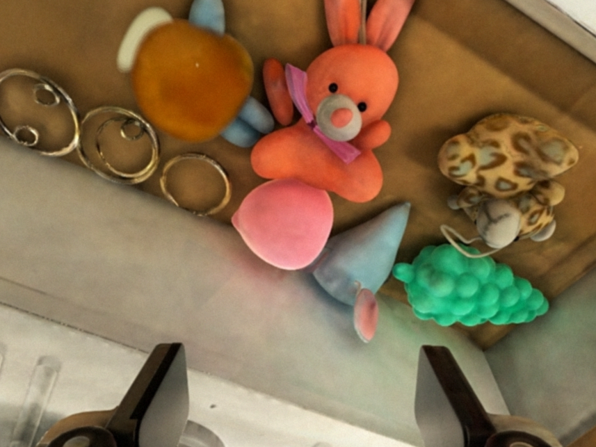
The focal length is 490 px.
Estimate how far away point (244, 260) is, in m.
0.243
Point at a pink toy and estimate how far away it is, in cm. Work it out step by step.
Position in the image: (291, 232)
Opposite edges: (248, 194), (323, 245)
Span in pixels = sqrt((323 - 248)^2 + (245 - 194)^2) = 91 px
Actual span ≈ 4.0 cm
Distance from the camera = focal length * actual span / span in pixels = 490 * 4.0 / 91 = 21.5 cm
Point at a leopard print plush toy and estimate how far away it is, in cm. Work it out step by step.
Position in the image: (503, 180)
Opposite edges: (506, 113), (511, 241)
Span in pixels = sqrt((511 - 506)^2 + (241 - 113)^2) = 128 px
Actual span ≈ 5.3 cm
Distance from the camera = focal length * actual span / span in pixels = 490 * 5.3 / 128 = 20.3 cm
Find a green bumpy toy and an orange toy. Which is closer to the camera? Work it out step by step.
Green bumpy toy: pixel (471, 295), depth ≈ 24.1 cm
Orange toy: pixel (170, 78), depth ≈ 17.7 cm
Comparison: 17.7 < 24.1
Closer to the camera: orange toy
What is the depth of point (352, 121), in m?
0.176
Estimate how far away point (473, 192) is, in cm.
21.2
